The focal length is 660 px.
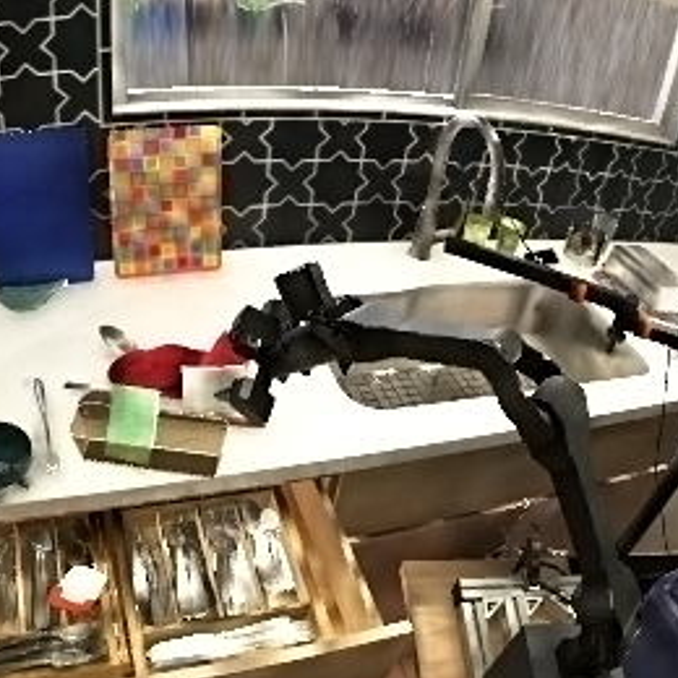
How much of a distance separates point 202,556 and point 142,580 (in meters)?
0.105

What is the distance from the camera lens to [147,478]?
90.5cm

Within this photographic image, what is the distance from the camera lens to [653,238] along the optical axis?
196.2 cm

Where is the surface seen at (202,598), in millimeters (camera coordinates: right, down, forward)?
(-206, 401, 951)

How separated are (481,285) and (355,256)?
302 millimetres

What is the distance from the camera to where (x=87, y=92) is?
1.141 meters

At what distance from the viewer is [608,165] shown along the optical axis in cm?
171.7

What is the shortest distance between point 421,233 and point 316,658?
3.337 ft

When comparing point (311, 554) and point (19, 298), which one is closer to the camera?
point (311, 554)

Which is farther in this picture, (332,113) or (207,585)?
(332,113)

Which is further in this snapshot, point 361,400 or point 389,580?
point 361,400

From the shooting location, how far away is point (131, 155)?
1.234 m

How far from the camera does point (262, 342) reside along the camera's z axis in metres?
0.845

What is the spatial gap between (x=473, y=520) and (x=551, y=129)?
0.978 metres

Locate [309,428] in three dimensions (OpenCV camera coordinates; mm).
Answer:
(-47, 143, 1043)

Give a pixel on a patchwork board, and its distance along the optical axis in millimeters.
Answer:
(176, 225), 1321 millimeters

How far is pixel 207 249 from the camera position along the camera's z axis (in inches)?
53.72

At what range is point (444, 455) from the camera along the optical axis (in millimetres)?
1123
